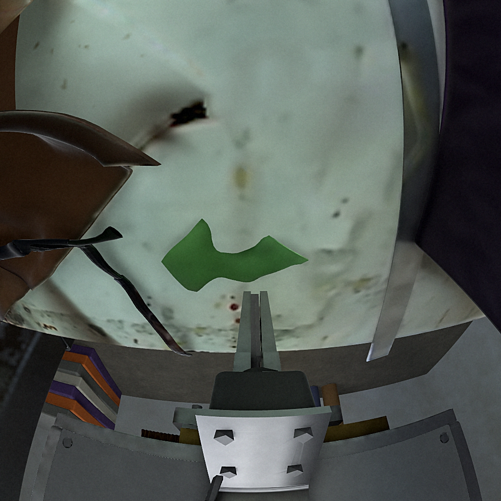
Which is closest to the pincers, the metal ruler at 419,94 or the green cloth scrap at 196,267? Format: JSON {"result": "green cloth scrap"}
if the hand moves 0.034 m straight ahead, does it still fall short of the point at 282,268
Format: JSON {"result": true}
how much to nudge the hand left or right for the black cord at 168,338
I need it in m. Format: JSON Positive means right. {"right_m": -0.073}
